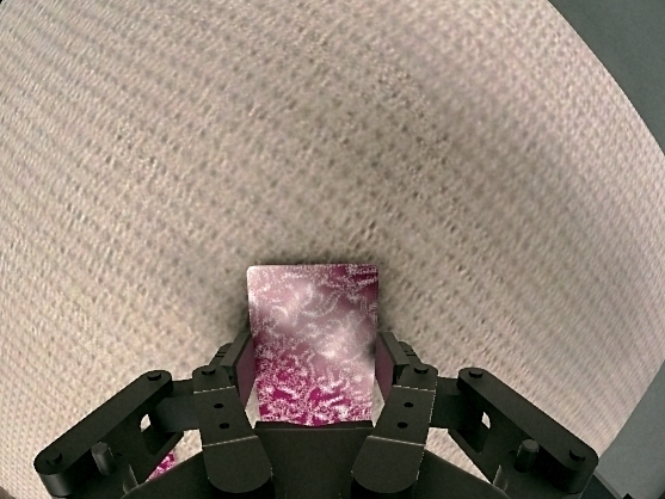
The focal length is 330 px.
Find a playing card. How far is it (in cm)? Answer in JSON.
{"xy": [300, 339], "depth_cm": 14.5}
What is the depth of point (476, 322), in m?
0.16
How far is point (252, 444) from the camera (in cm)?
6.0
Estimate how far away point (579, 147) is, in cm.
14.0
